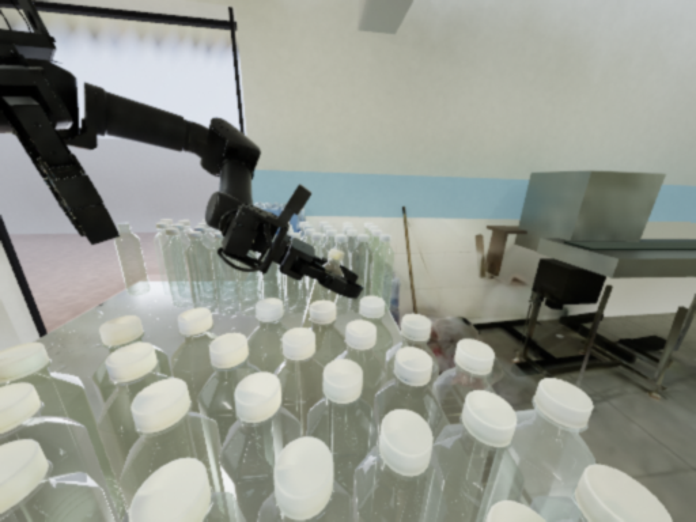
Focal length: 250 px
The depth of the bottle at pixel x=382, y=264 is 669 mm.
The distance separating the bottle at pixel x=382, y=264 and the spot at pixel x=89, y=144 is roughly 674 mm.
The depth at the spot at pixel x=581, y=499 is 124 mm.
The depth of the spot at pixel x=245, y=166 exceeds that of the spot at pixel x=525, y=509 by 519 mm.
